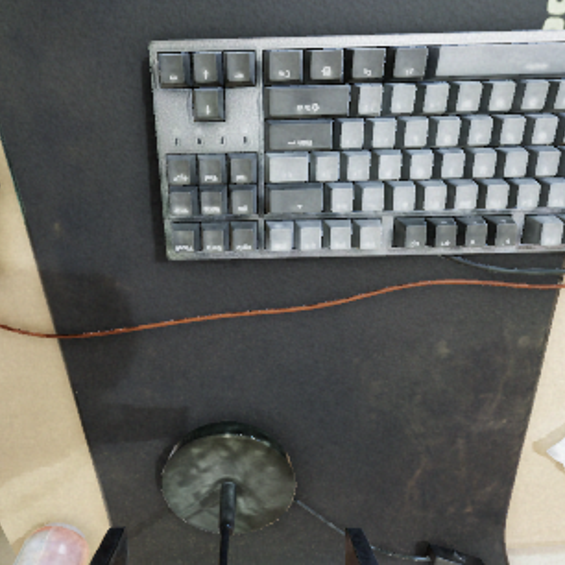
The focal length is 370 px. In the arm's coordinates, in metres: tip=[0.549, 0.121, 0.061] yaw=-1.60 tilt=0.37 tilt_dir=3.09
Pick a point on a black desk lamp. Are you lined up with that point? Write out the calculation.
Black desk lamp: at (246, 492)
Spot straight below the gripper: (244, 341)
Offset right in the picture: about 0.001 m
Offset up in the picture: about -0.144 m
Picture right, in the arm's axes = (cos(yaw), sin(yaw)) = (cos(-1.60), sin(-1.60)) = (-0.029, -1.000)
Picture up, in the arm's axes = (-sin(yaw), cos(yaw)) = (1.000, -0.029)
Move = offset right * picture right + offset up * picture up = 0.001 * (-0.029, -1.000) + (-0.144) * (1.000, -0.029) = (-0.144, 0.003) m
Goal = tip + move = (0.549, 0.121) + (-0.144, 0.003) = (0.405, 0.124) m
Length of the move = sqrt((-0.144)^2 + 0.003^2) = 0.144 m
Lined up (within 0.02 m)? 0.144 >= 0.02, so no
